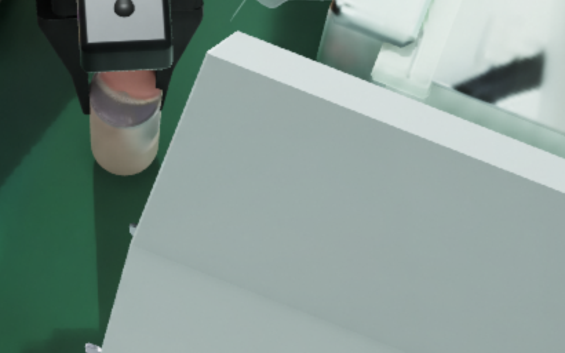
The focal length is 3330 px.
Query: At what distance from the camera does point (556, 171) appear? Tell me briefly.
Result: Relative to the camera, point (556, 171) sits at a depth of 137 cm.
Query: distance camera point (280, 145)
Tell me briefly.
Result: Looking through the camera, point (280, 145) is about 141 cm away.
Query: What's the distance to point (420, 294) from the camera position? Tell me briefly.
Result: The camera sees point (420, 294) at a depth of 148 cm.
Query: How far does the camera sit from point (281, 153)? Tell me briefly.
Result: Along the camera's viewing axis, point (281, 153) is 142 cm out.
